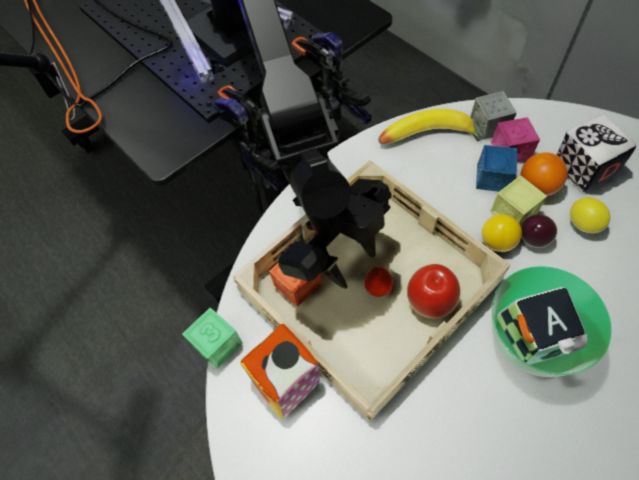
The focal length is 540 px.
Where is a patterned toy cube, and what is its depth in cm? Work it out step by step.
Position in the image: (281, 355)
Opposite edges: (259, 391), (307, 348)
Span in the image = sqrt((307 - 259)^2 + (391 - 348)^2) = 64 px
Real span ≈ 8.2 cm
Distance from the camera = focal length * real span / span in the image = 540 * 8.2 / 64 = 69.2 cm
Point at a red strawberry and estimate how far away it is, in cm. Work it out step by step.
Position in the image: (373, 285)
Opposite edges: (378, 266), (378, 297)
Span in the image = 297 - 266 = 31 px
Real span ≈ 4.6 cm
Distance from the camera = focal length * real span / span in the image = 540 * 4.6 / 31 = 80.1 cm
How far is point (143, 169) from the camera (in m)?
0.938
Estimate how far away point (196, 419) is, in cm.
147.9
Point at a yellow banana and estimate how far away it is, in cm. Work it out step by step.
Position in the image: (399, 132)
Opposite edges: (387, 127), (473, 124)
Span in the image = sqrt((473 - 387)^2 + (127 - 124)^2) = 86 px
Real span ≈ 15.4 cm
Distance from the camera = focal length * real span / span in the image = 540 * 15.4 / 86 = 96.7 cm
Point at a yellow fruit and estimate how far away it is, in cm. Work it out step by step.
Position in the image: (591, 216)
Opposite edges: (576, 201), (603, 228)
Span in the image = sqrt((603 - 576)^2 + (228 - 201)^2) = 38 px
Real span ≈ 5.9 cm
Distance from the camera = focal length * real span / span in the image = 540 * 5.9 / 38 = 83.8 cm
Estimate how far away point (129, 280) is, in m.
1.694
